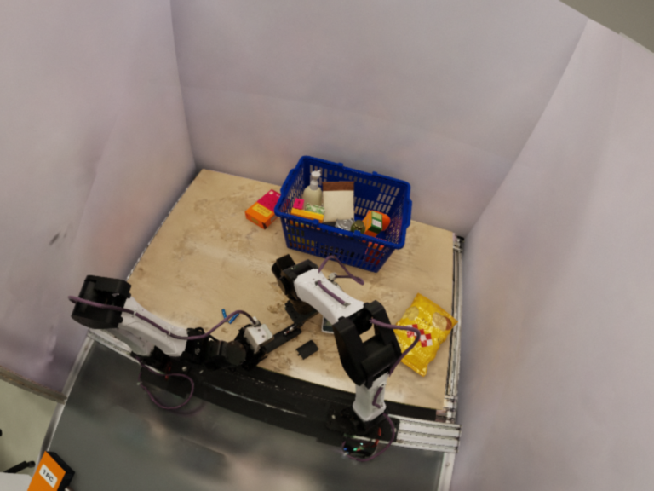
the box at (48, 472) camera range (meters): 0.476
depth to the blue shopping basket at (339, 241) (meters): 0.966
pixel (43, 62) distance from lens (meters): 0.410
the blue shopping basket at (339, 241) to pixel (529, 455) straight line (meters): 0.772
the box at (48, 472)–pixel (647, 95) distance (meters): 1.660
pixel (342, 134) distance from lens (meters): 1.013
